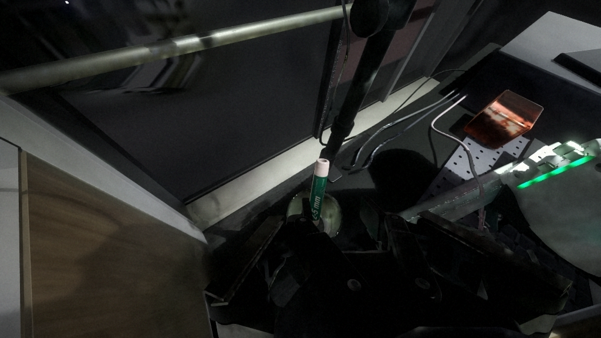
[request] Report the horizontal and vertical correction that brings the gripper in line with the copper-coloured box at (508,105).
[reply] Move 0.374 m to the right and 0.104 m up to align with the copper-coloured box at (508,105).
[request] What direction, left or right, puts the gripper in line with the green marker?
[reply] Going by the photo, left.
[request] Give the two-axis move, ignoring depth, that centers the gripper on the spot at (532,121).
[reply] 0.394 m to the right and 0.075 m up, roughly.
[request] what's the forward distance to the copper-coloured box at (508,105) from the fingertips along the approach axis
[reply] The copper-coloured box at (508,105) is 0.202 m ahead.
